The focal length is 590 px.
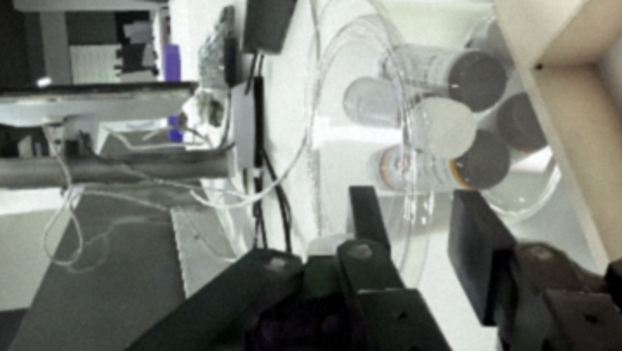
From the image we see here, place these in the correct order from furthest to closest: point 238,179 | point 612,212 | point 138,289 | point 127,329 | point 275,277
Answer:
point 138,289
point 238,179
point 127,329
point 612,212
point 275,277

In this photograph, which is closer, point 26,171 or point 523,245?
point 523,245

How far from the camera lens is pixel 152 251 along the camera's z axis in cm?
139.4

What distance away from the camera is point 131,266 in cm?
129.3

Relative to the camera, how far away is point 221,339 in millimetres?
99

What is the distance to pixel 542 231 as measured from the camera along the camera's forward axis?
24.9 centimetres

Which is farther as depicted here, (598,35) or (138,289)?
(138,289)

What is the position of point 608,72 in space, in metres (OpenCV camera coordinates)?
(0.102, -0.036, 0.204)

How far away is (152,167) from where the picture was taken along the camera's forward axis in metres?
1.066

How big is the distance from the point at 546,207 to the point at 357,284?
15.9cm

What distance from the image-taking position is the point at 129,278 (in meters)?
1.222

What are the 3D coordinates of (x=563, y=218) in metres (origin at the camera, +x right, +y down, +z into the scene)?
(0.100, 0.017, 0.236)

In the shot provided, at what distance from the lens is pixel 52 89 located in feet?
2.652

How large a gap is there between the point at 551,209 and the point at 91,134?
961mm

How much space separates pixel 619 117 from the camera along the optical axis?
200mm

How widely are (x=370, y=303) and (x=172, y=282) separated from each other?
1.154m

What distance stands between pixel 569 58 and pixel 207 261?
1.082 m

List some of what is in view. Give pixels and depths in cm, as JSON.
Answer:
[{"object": "monitor", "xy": [18, 98], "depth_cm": 80.4}, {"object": "hub", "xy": [273, 19], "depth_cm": 62.7}, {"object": "keyboard", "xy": [221, 28], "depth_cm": 105.4}]
